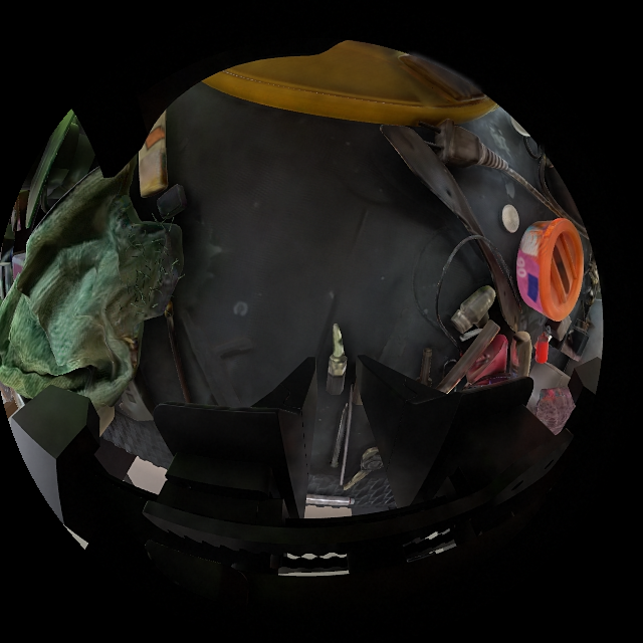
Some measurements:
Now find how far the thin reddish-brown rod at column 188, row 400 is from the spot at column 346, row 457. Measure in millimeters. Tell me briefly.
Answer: About 124 mm.
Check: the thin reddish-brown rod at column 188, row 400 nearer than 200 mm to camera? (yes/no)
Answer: Yes.
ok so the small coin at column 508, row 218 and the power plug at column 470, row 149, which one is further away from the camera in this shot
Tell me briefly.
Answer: The small coin is deeper.
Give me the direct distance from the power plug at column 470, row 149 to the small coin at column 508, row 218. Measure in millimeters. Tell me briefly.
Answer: It's about 56 mm.
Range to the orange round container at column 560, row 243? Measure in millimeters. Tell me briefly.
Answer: I'd estimate 83 mm.
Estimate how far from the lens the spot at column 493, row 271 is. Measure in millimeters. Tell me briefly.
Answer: Roughly 103 mm.
